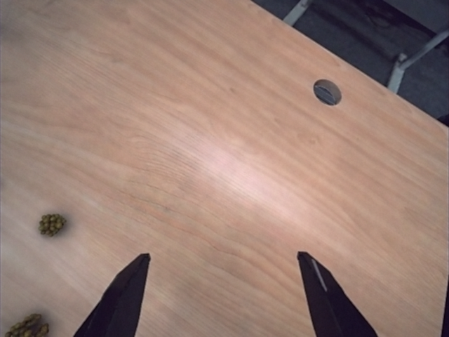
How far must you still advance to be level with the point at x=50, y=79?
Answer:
7.6 in
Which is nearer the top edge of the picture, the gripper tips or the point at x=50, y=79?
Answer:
the point at x=50, y=79
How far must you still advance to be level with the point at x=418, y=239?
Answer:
4.5 in
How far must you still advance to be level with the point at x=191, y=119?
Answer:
7.3 in
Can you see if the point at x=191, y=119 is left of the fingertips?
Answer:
yes
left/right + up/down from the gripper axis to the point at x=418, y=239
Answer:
10.1 in right, 4.7 in down
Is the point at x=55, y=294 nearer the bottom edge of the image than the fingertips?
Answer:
yes
